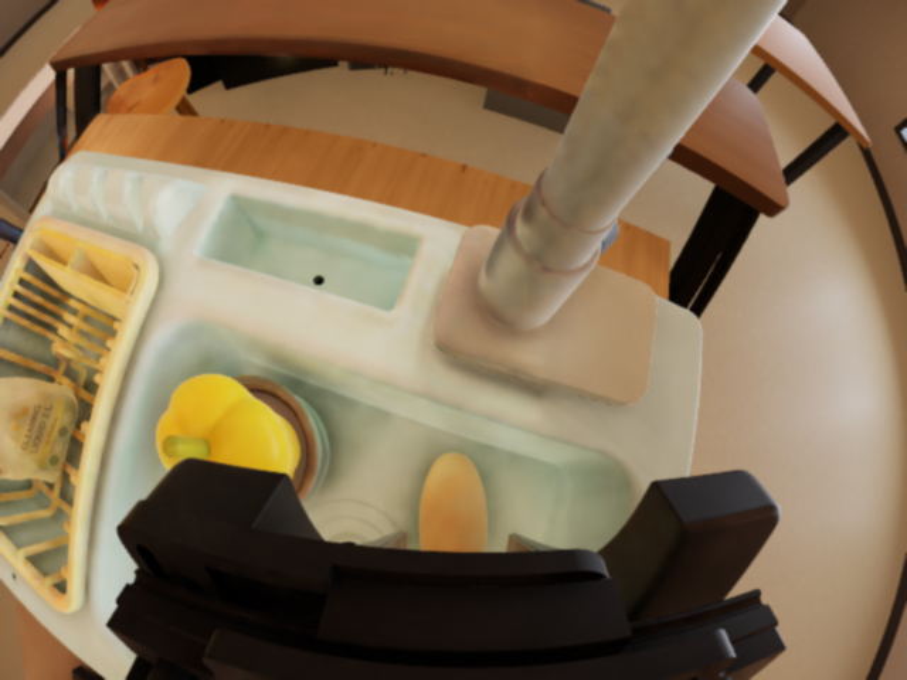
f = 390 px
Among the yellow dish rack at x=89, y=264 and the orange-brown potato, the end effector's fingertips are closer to the orange-brown potato.
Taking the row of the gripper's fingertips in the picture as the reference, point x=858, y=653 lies below it.
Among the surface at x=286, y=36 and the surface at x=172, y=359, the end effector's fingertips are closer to the surface at x=172, y=359.
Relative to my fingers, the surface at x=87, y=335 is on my left.
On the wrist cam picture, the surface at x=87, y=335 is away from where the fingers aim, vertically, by 69 millimetres up.
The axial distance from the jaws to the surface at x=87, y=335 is 53 millimetres.
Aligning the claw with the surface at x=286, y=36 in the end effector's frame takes 101 millimetres left and 234 millimetres up.
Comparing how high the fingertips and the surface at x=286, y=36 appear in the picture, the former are lower.
